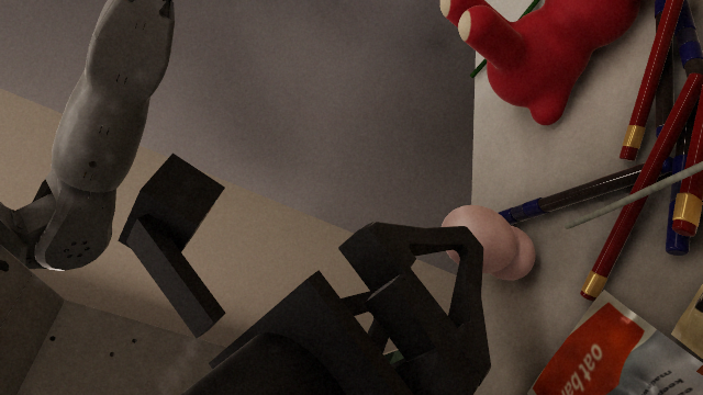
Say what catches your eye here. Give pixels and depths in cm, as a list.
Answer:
- red toy cat (549, 38): 30.7 cm
- grey green leaf stem (654, 189): 21.1 cm

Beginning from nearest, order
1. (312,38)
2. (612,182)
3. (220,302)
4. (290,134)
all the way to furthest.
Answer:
(612,182) < (312,38) < (290,134) < (220,302)

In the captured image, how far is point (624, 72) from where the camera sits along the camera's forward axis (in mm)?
298

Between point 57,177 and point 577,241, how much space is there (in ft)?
2.257

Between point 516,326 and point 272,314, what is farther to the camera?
point 516,326

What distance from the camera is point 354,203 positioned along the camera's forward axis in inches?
46.73

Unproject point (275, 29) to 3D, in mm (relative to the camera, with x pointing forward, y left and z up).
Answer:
(803, 120, 265)

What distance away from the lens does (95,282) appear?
1.892 meters

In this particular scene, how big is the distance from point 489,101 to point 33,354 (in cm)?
40.1

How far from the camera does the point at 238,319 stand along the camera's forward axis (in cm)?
201.6

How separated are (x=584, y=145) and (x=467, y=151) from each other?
2.250ft

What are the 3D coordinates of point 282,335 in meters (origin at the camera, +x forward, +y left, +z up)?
(0.187, 0.025, -0.051)

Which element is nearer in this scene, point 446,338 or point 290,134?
point 446,338

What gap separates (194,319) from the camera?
193 mm

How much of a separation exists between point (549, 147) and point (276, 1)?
0.557 m

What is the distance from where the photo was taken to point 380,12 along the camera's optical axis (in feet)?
2.465

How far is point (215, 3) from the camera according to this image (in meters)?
0.779

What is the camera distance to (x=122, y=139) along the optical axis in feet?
2.277
